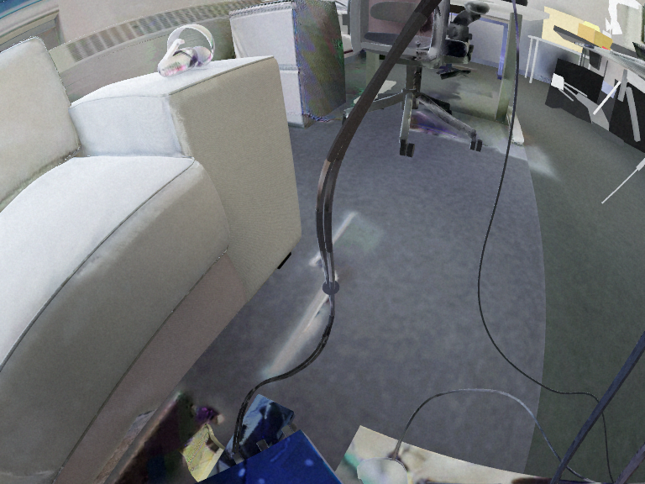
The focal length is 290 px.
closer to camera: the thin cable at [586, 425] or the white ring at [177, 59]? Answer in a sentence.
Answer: The thin cable is nearer.
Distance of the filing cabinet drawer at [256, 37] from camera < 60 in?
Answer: Yes
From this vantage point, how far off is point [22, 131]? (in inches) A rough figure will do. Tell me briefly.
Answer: Around 16 in.
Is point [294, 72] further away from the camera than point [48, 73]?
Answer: Yes
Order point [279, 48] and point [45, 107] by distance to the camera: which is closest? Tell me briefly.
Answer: Going with point [45, 107].
